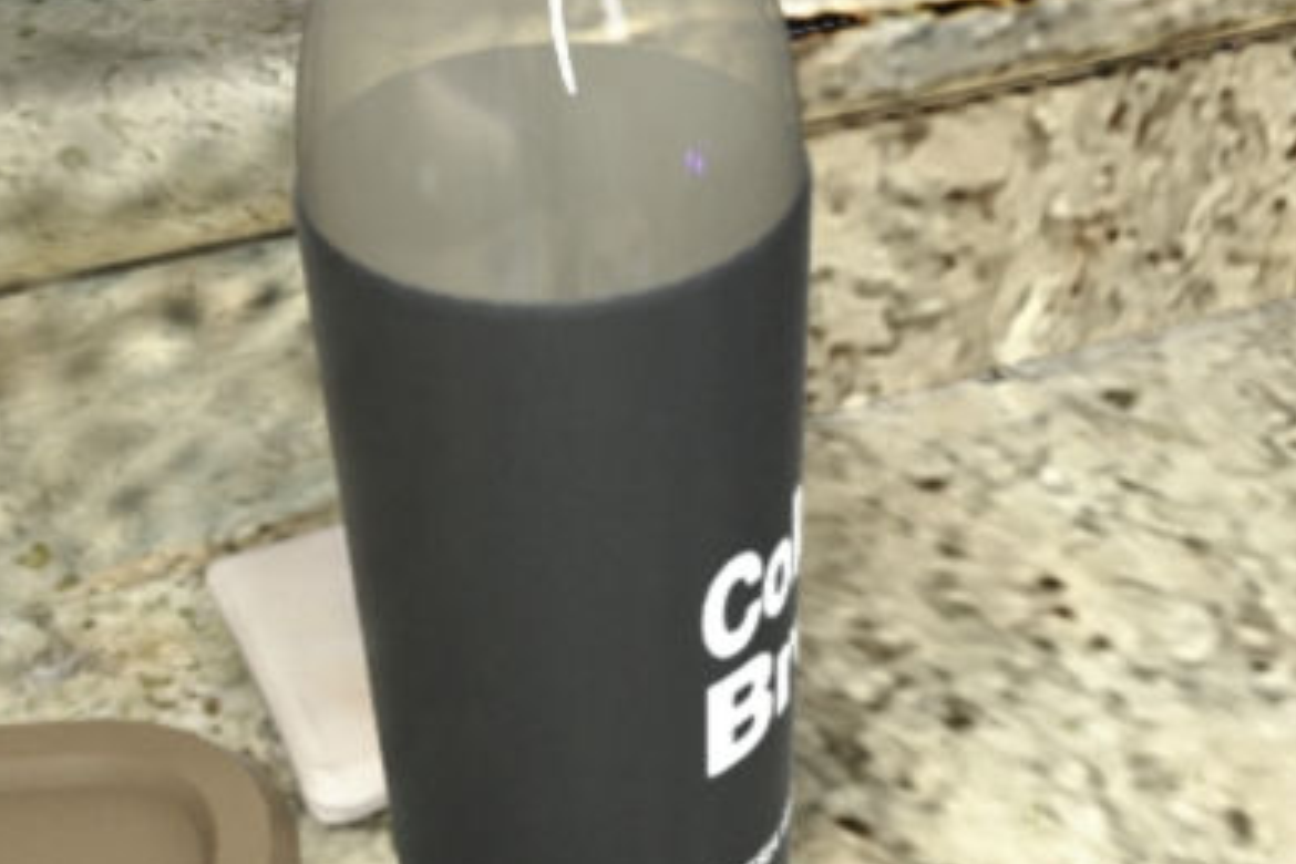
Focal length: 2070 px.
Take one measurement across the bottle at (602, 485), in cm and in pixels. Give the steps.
True span ≈ 6.7 cm
Opposite edges: (339, 495), (803, 479)
Span in pixels = √((803 - 339)² + (495 - 479)²) = 464 px
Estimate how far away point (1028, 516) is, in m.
0.480
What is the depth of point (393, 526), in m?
0.290
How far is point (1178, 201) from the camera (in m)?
0.508
